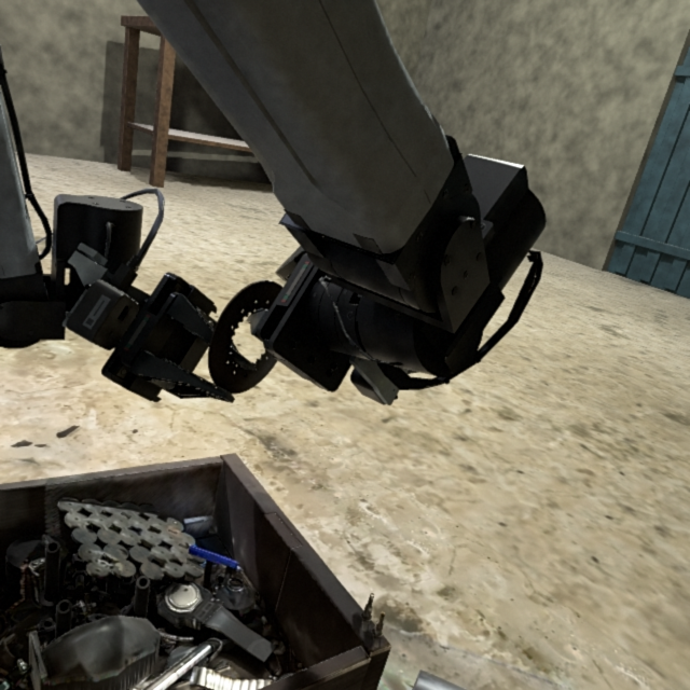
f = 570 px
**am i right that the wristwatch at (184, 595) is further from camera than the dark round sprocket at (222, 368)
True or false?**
true

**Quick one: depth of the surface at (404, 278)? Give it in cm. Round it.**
24 centimeters

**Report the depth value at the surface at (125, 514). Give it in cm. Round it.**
59 centimeters

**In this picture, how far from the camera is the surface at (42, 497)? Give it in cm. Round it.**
56 centimeters

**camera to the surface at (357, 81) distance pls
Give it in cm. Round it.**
18 centimeters

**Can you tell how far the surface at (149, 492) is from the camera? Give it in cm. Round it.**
62 centimeters

